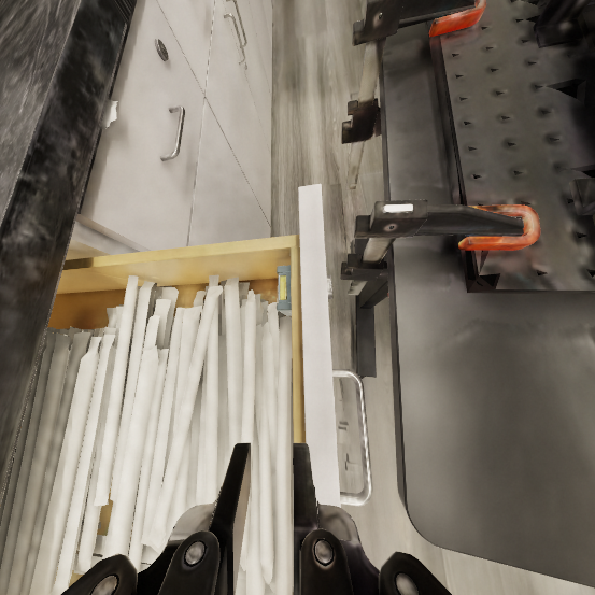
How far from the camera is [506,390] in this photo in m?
0.143

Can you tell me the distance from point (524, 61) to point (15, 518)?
1.953 feet

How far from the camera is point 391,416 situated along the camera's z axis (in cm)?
84.1

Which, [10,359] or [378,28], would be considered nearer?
[10,359]

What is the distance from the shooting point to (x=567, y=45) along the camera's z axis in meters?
0.170

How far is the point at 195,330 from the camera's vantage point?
0.221 metres

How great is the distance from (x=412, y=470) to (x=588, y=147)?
0.253 m

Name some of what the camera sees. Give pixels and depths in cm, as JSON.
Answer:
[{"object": "cabinet door", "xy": [223, 178], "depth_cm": 49.6}, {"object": "wrapped straw", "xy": [171, 475], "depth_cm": 18.4}]

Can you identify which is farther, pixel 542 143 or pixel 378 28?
pixel 378 28

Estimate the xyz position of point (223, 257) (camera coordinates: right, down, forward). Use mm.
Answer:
(-75, -41, 190)

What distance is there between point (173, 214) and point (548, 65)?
43.7 cm

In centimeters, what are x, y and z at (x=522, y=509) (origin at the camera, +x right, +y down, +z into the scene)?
(12.8, 12.2, 13.1)

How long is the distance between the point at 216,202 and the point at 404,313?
474 millimetres

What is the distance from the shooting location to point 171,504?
0.610 feet

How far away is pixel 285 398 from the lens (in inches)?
7.77

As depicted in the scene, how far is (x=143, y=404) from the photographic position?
0.206 meters

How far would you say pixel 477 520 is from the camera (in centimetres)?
13.2

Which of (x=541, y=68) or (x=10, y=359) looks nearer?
(x=10, y=359)
